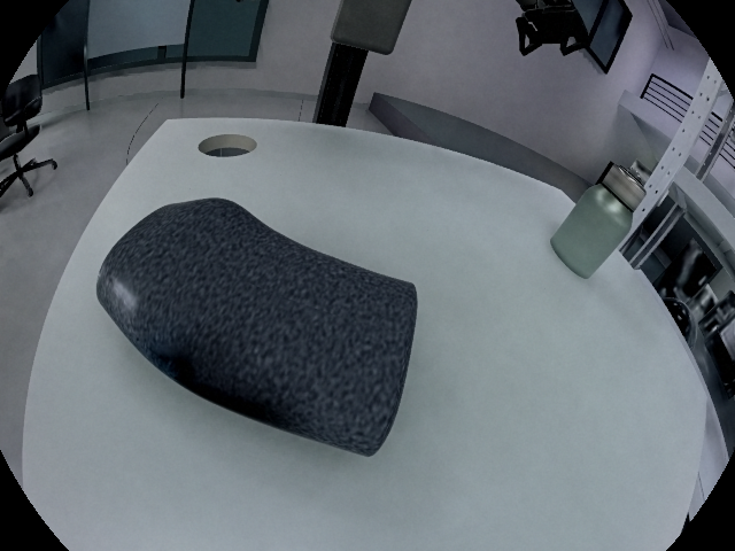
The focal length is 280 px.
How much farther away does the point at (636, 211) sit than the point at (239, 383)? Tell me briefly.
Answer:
About 37.9 cm further away.
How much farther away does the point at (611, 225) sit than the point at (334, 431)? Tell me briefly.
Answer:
The point at (611, 225) is 14.4 cm farther back.
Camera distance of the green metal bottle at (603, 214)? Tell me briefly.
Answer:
Roughly 21.4 cm from the viewpoint.
